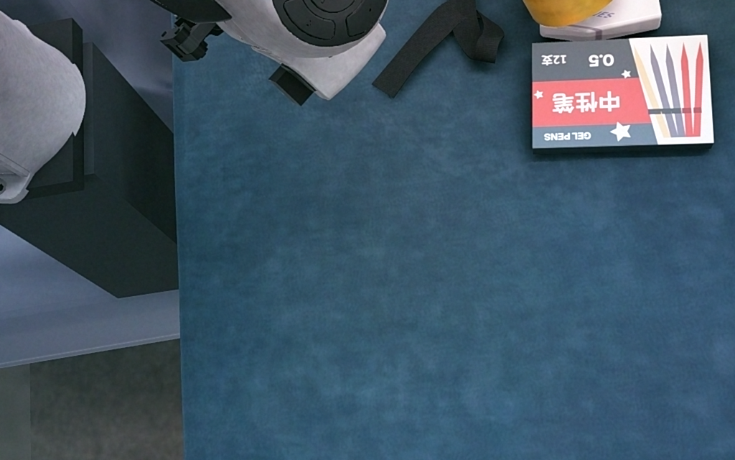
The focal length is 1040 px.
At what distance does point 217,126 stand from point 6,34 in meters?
0.20

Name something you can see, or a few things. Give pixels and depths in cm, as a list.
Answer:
- black backpack [474,47]: 93.4 cm

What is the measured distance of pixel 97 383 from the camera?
1.74 metres

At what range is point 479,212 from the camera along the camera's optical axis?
890mm

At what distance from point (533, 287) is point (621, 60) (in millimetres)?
211

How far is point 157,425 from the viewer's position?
1.69m

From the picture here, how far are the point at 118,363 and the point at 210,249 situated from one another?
886 mm

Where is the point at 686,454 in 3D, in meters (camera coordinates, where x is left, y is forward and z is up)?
(-0.245, 0.799, -0.172)

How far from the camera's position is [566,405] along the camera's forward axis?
827mm

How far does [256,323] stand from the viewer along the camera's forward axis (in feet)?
2.94

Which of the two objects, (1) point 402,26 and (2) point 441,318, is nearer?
(2) point 441,318

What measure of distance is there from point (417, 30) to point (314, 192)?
0.18 meters

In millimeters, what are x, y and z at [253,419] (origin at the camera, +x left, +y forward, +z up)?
(96, 869, -158)

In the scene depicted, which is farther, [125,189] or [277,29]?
[125,189]

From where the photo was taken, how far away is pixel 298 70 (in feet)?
2.29

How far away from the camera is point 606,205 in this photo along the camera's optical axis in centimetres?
87.2

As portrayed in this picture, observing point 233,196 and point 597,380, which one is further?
point 233,196

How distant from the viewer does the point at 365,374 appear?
86.4cm
